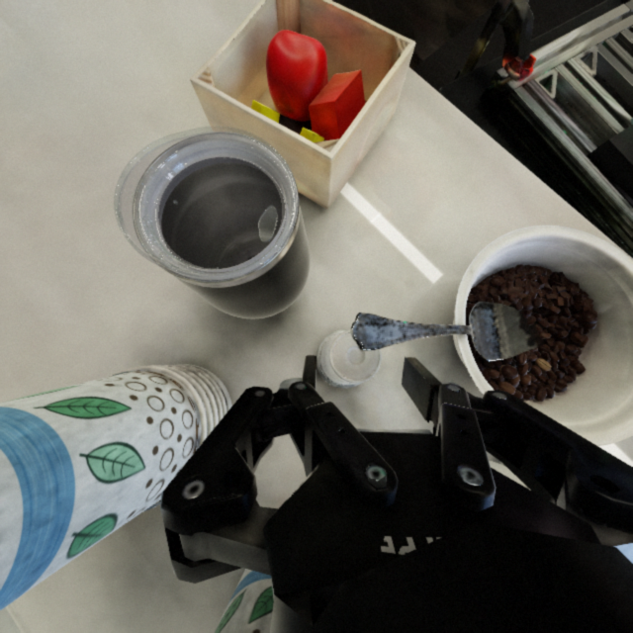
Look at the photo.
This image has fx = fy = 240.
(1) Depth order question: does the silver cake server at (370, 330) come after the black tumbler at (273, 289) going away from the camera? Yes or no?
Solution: No.
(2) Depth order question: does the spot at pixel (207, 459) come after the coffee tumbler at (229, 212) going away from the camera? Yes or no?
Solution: No.
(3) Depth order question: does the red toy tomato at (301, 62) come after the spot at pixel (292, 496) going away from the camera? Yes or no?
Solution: Yes.
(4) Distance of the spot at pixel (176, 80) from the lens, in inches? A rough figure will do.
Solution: 11
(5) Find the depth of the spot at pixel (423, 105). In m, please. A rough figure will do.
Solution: 0.27
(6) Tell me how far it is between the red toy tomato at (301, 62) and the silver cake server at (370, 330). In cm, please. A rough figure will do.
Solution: 23
